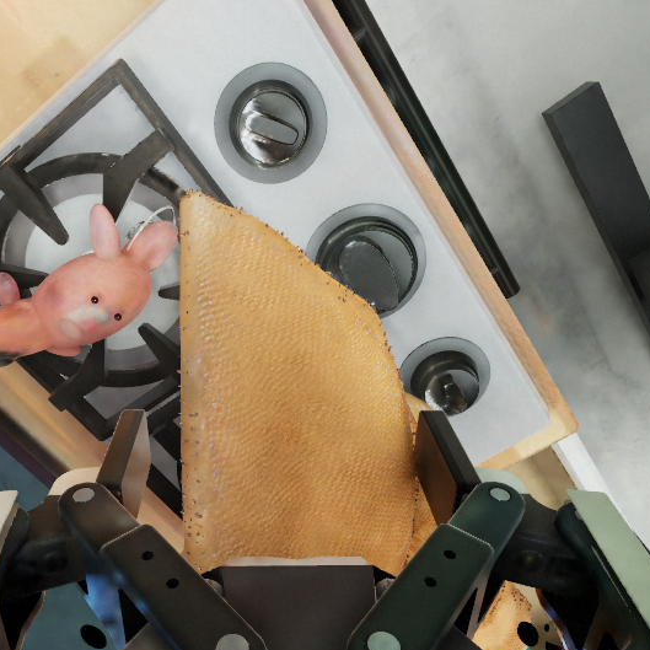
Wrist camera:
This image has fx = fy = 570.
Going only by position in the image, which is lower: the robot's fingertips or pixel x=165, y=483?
Pixel x=165, y=483 is lower in the image.
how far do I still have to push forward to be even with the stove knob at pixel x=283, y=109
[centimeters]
Roughly 9.1 centimeters.
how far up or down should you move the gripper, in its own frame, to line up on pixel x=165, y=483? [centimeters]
Move 11.3 centimeters down.
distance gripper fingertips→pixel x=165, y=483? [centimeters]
The fingertips are 16.4 centimeters from pixel x=165, y=483.
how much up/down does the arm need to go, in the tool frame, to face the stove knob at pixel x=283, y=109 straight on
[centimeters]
The stove knob at pixel x=283, y=109 is 9.0 centimeters up.
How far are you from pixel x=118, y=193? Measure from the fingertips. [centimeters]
Around 12.4 centimeters, I'd say.
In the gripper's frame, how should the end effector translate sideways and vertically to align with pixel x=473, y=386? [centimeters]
Go 10.5 centimeters to the right and 4.2 centimeters down.
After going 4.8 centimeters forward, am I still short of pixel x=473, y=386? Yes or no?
Yes.
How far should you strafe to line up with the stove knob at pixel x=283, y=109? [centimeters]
Should be 0.3 centimeters to the right.
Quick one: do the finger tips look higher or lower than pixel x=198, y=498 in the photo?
In the photo, the finger tips appear higher than pixel x=198, y=498.
